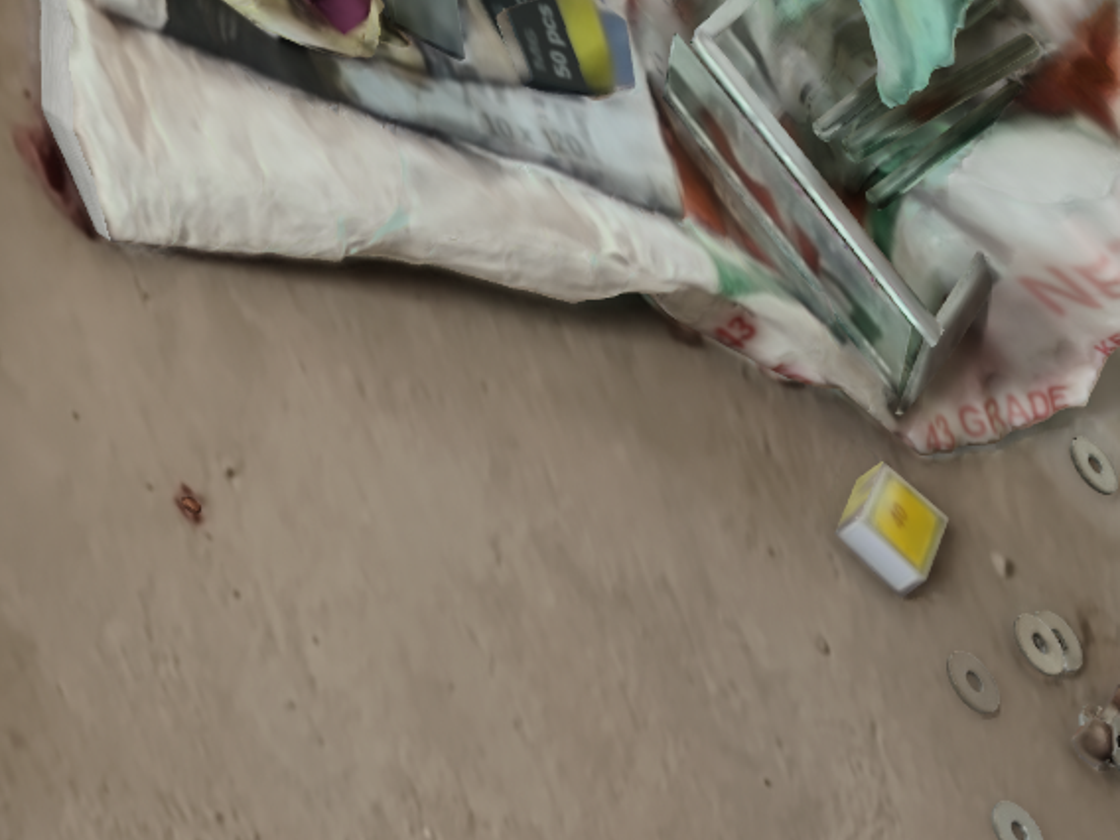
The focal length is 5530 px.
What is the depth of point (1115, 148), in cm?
218.3
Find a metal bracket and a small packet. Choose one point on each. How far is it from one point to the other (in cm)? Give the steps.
Metal bracket: pixel (811, 239), depth ~ 217.2 cm
Small packet: pixel (582, 38), depth ~ 214.4 cm
Offset in the image plane ~ 12.2 cm
Depth offset = 217.2 - 214.4 = 2.8 cm
Distance = sqrt(offset in the image plane**2 + depth offset**2) = sqrt(12.2**2 + 2.8**2) = 12.5 cm
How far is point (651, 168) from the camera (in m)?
2.119
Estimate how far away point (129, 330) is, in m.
1.884
